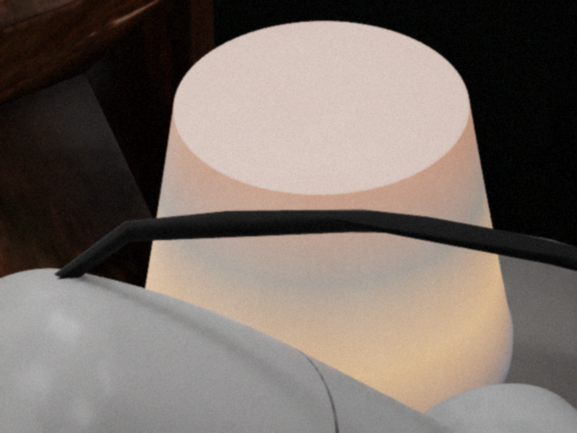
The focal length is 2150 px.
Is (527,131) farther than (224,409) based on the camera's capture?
Yes

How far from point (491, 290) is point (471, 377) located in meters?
0.044

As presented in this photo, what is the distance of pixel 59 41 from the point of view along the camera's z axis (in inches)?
46.61

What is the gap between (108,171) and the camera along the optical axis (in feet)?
4.393

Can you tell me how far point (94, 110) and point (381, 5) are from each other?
0.900ft

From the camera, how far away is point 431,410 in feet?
2.777

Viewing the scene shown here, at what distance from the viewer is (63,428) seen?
0.594 m

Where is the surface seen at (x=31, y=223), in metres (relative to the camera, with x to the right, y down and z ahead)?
(-0.157, 0.004, 1.312)

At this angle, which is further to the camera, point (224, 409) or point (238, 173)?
point (238, 173)

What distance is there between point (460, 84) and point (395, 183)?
0.081 meters

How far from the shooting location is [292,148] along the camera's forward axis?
98.0 centimetres

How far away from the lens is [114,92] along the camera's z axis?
1.345 metres

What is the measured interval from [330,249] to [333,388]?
11.96 inches

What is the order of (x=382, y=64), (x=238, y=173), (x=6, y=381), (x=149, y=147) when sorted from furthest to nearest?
(x=149, y=147) > (x=382, y=64) > (x=238, y=173) > (x=6, y=381)

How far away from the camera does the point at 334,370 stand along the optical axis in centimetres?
68.6

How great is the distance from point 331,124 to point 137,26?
1.047 feet

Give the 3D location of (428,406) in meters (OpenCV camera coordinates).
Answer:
(0.067, 0.090, 1.023)

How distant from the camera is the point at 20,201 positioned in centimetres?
131.3

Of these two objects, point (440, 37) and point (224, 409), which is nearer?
point (224, 409)

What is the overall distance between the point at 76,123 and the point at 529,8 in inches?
12.95

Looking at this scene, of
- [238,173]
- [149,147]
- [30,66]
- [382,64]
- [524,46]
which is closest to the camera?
[238,173]

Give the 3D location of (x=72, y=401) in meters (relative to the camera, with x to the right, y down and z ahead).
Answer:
(-0.060, 0.051, 0.596)

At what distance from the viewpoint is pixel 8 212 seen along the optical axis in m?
1.308
